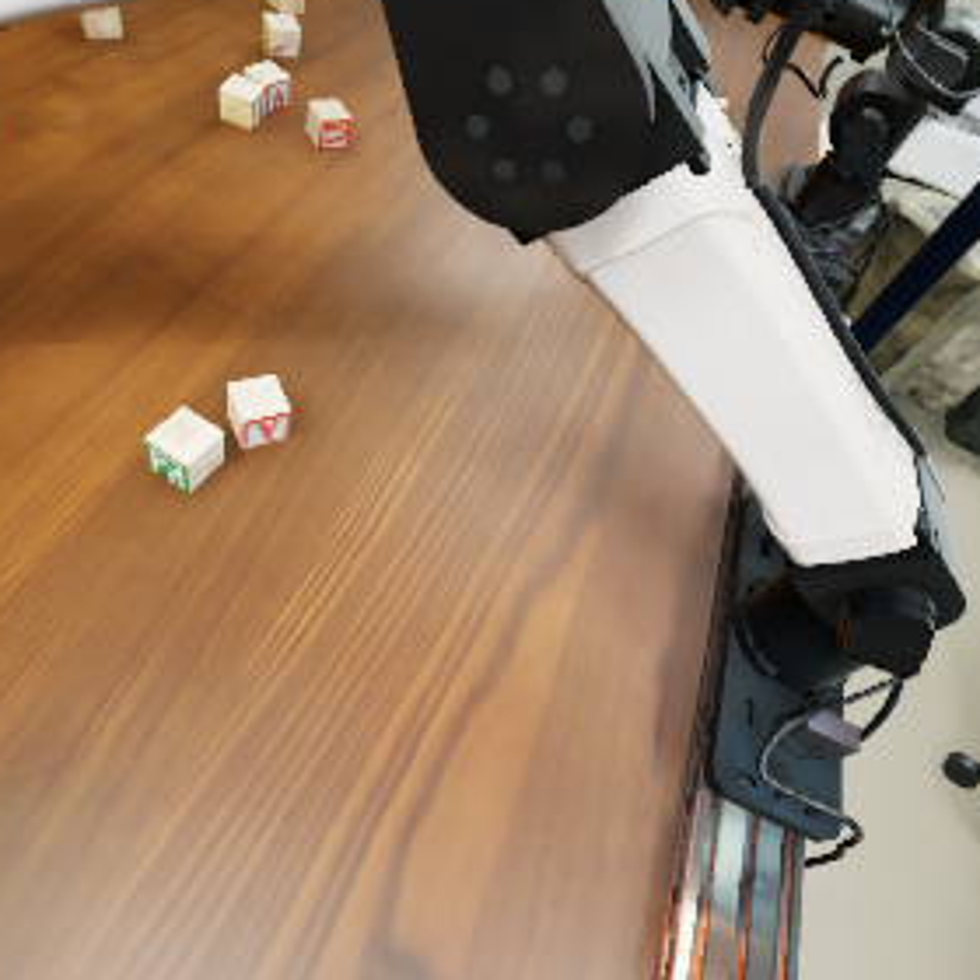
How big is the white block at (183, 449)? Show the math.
Real size ≈ 3.9 cm
Endpoints: (164, 478), (203, 420)
Size in pixels = √((203 - 164)² + (478 - 420)²) = 70 px
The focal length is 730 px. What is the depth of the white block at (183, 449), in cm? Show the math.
Depth = focal length · real size / size in pixels = 730 · 3.9 / 70 = 40.7 cm
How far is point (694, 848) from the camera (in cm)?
35.5
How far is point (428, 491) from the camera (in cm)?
46.6
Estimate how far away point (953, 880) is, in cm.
116.6
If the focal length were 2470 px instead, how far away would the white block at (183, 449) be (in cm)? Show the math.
Depth = focal length · real size / size in pixels = 2470 · 3.9 / 70 = 137.6 cm
